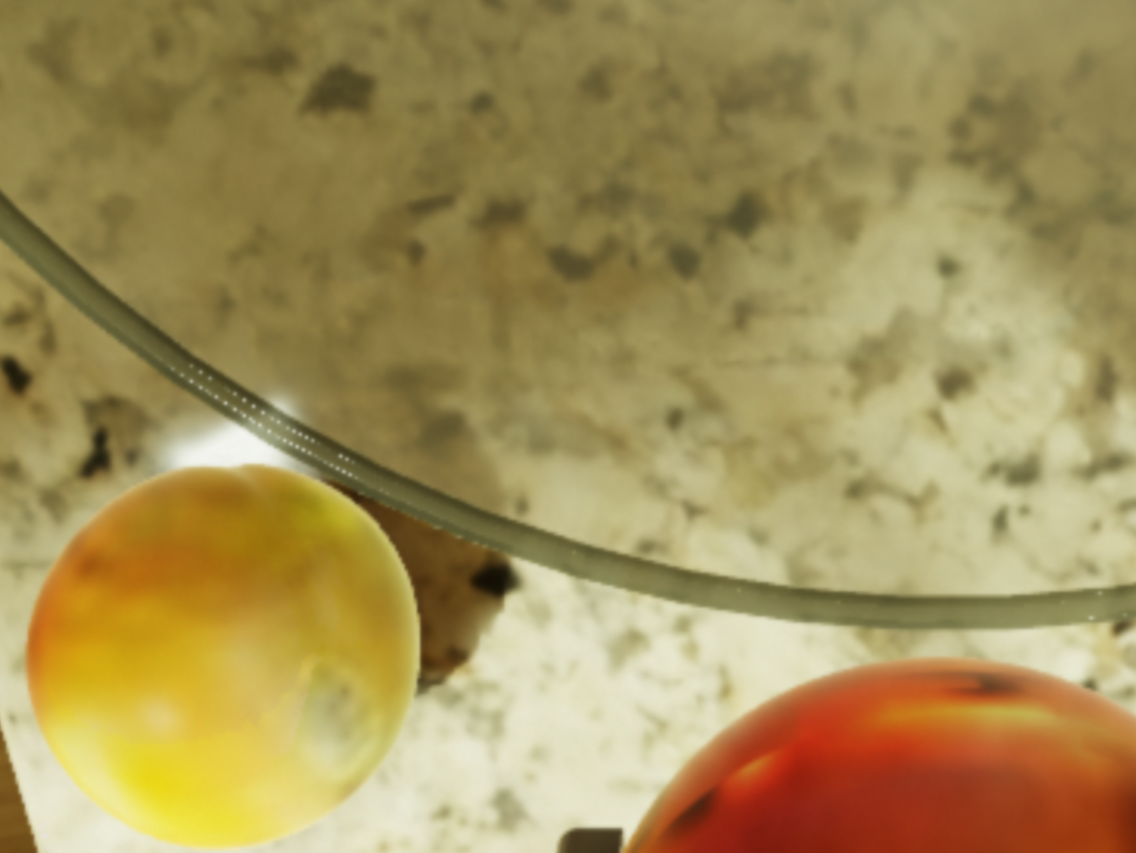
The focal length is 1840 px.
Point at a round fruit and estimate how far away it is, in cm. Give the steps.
Pixel: (213, 652)
Edges: (85, 793), (365, 514)
Size in the image = sqrt((365 - 85)^2 + (793 - 514)^2) = 395 px
Physical size ≈ 5.9 cm
Distance from the camera = focal length * physical size / size in the image = 1840 * 5.9 / 395 = 27.5 cm
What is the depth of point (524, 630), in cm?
33.0
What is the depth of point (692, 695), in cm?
33.2
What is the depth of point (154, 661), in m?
0.270
